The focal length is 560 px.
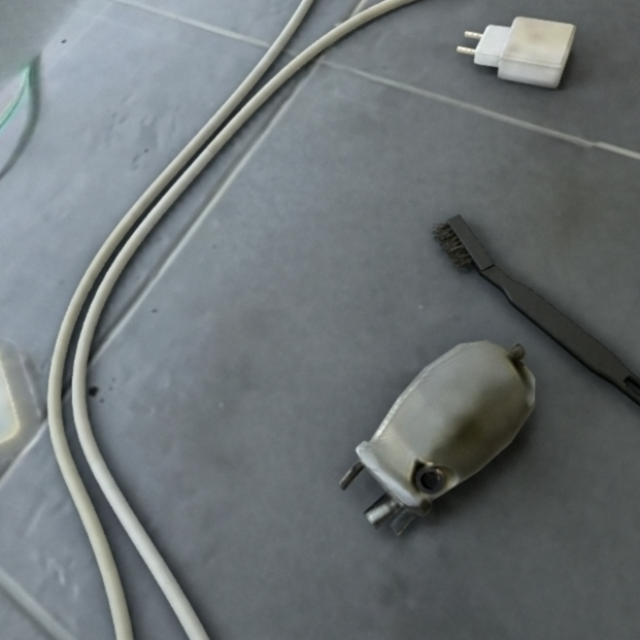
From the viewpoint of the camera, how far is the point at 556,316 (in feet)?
1.13

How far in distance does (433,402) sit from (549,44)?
0.950 feet

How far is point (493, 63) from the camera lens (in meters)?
0.43

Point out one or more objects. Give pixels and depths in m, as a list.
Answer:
- white charger plug (525, 46): 0.411 m
- dark wire brush (585, 350): 0.335 m

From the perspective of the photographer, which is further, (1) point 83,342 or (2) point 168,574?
(1) point 83,342

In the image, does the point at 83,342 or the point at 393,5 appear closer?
the point at 83,342

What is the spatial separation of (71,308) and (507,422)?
30.9 cm

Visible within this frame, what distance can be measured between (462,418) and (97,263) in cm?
29.1

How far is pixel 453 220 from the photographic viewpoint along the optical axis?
0.38m

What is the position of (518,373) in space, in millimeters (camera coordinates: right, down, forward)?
(106, 28, 302)

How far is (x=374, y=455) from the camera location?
0.30m

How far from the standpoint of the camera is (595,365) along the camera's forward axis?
330mm

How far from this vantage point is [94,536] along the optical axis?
13.57 inches

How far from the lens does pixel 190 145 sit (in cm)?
45.5

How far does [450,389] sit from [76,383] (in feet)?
0.83

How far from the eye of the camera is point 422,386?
308 millimetres

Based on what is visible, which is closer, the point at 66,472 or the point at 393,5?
the point at 66,472

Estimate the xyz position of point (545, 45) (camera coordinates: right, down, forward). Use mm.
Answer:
(166, -201, 408)
